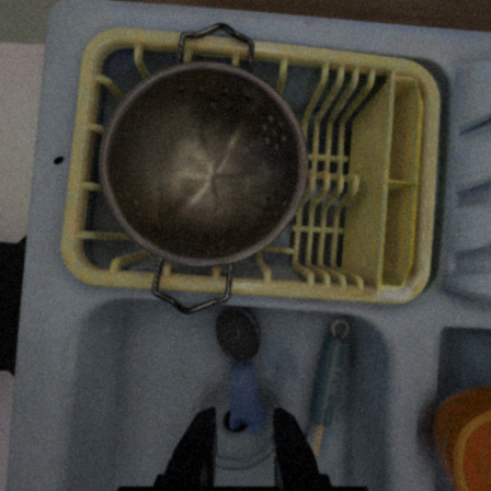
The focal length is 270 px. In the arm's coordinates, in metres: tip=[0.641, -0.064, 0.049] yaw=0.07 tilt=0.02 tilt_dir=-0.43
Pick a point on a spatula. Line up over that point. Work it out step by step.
Spatula: pixel (324, 390)
Spot straight below the gripper: (245, 396)
Gap right in the image ≈ 0.054 m
Gap up in the image ≈ 0.000 m
Image right, in the arm's axes = (cos(yaw), sin(yaw)) = (cos(0.07), sin(0.07)) = (0.998, 0.070)
Image up, in the arm's axes = (-sin(yaw), cos(yaw)) = (-0.070, 0.998)
Move = gap right · image right + gap up · image up = 0.054 · (0.998, 0.070) + 0.000 · (-0.070, 0.998) = (0.054, 0.004) m
Goal = tip + move = (0.641, -0.064) + (0.054, 0.004) = (0.695, -0.060) m
Length of the move = √(0.054² + 0.004²) = 0.054 m
Already lined up (within 0.02 m)? 0.054 ≥ 0.02, so no
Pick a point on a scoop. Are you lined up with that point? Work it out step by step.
Scoop: pixel (246, 343)
Spot straight below the gripper: (245, 396)
Gap right in the image ≈ 0.000 m
Gap up in the image ≈ 0.028 m
Image right, in the arm's axes = (cos(yaw), sin(yaw)) = (cos(0.07), sin(0.07)) = (0.998, 0.070)
Image up, in the arm's axes = (-sin(yaw), cos(yaw)) = (-0.070, 0.998)
Move = gap right · image right + gap up · image up = 0.000 · (0.998, 0.070) + 0.028 · (-0.070, 0.998) = (-0.002, 0.028) m
Goal = tip + move = (0.641, -0.064) + (-0.002, 0.028) = (0.639, -0.036) m
Length of the move = √((-0.002)² + 0.028²) = 0.028 m
Lined up (within 0.02 m)? 0.028 ≥ 0.02, so no
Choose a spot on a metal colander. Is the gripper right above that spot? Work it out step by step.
Metal colander: pixel (171, 167)
Spot straight below the gripper: (245, 396)
Gap right in the image ≈ -0.043 m
Gap up in the image ≈ 0.145 m
Image right, in the arm's axes = (cos(yaw), sin(yaw)) = (cos(0.07), sin(0.07)) = (0.998, 0.070)
Image up, in the arm's axes = (-sin(yaw), cos(yaw)) = (-0.070, 0.998)
Move = gap right · image right + gap up · image up = -0.043 · (0.998, 0.070) + 0.145 · (-0.070, 0.998) = (-0.053, 0.142) m
Goal = tip + move = (0.641, -0.064) + (-0.053, 0.142) = (0.588, 0.078) m
Length of the move = √((-0.053)² + 0.142²) = 0.152 m
Lined up (within 0.02 m)? 0.152 ≥ 0.02, so no
